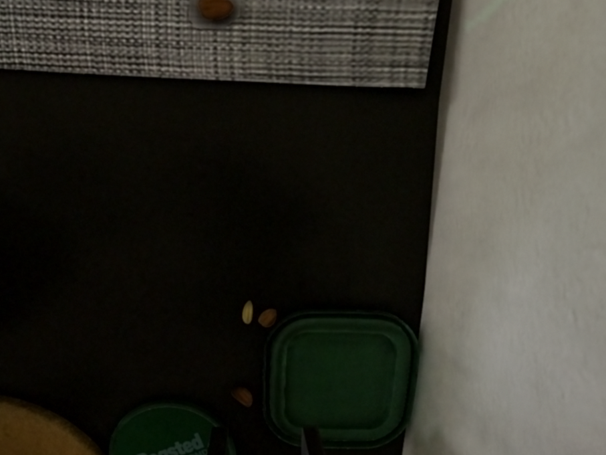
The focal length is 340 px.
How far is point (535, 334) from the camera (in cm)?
12.1
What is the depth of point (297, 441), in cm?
22.8
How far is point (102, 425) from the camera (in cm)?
23.5
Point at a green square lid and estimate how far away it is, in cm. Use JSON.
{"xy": [361, 381], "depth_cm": 21.8}
